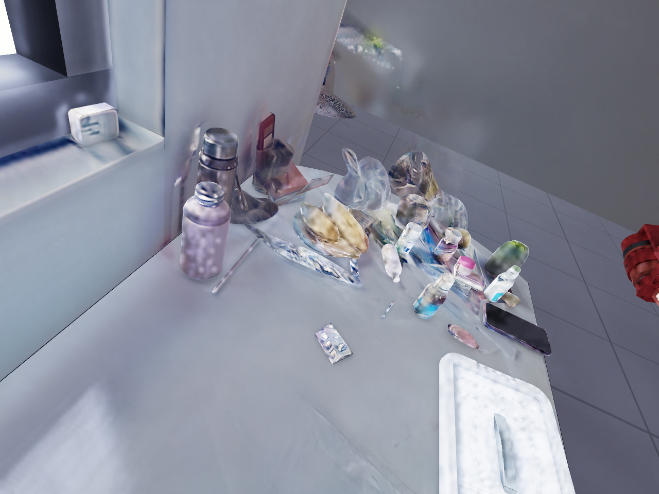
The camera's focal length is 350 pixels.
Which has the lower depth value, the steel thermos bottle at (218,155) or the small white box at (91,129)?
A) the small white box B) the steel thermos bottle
A
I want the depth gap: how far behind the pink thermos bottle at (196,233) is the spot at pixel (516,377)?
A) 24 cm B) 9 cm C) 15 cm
C
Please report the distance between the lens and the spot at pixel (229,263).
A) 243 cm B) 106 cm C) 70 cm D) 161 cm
C
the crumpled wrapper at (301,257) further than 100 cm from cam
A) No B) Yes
A
